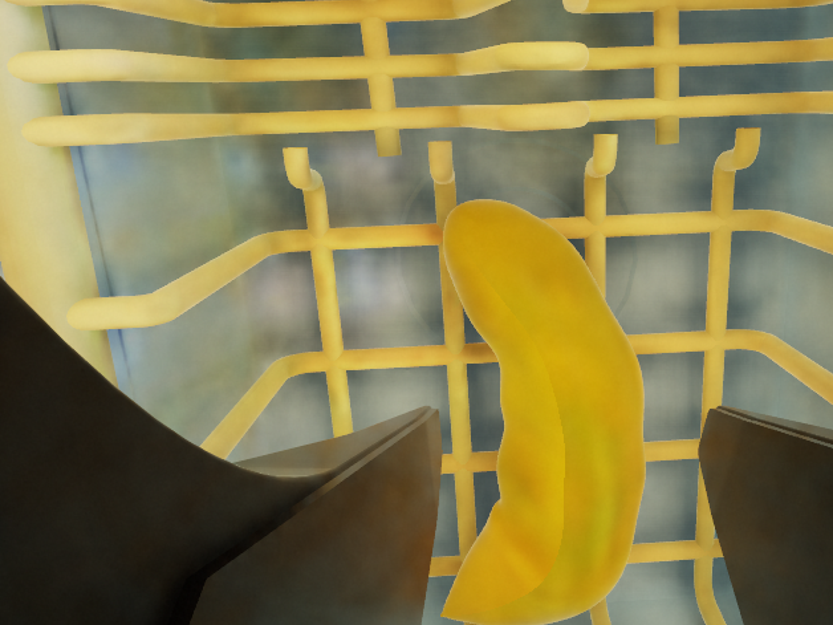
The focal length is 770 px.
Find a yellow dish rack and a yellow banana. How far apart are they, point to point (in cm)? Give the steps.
Yellow dish rack: pixel (31, 226), depth: about 9.1 cm
Yellow banana: pixel (545, 568), depth: about 14.1 cm
Difference across the image: about 8.3 cm
Depth difference = 14.1 - 9.1 = 5.0 cm
Distance = sqrt(difference across the image^2 + depth difference^2) = sqrt(8.3^2 + 5.0^2) = 9.7 cm
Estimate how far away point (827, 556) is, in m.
0.082
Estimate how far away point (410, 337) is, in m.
0.162
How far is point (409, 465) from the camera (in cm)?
9.4
